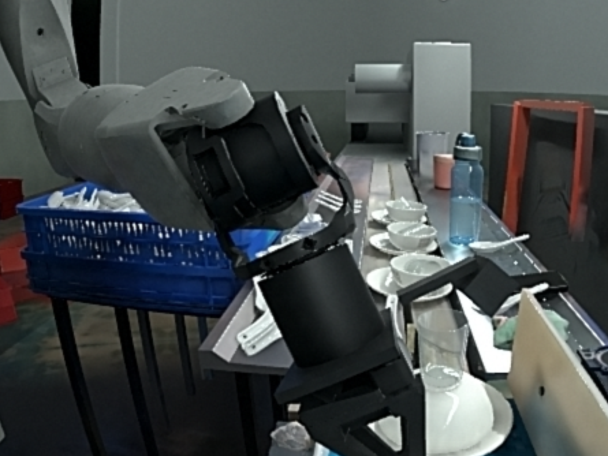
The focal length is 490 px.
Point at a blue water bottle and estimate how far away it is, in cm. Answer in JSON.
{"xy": [469, 176], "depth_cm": 105.4}
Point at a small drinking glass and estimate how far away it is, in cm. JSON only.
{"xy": [450, 351], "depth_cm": 40.4}
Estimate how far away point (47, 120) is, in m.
0.485
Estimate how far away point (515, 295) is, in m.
0.733
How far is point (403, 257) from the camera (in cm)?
91.6
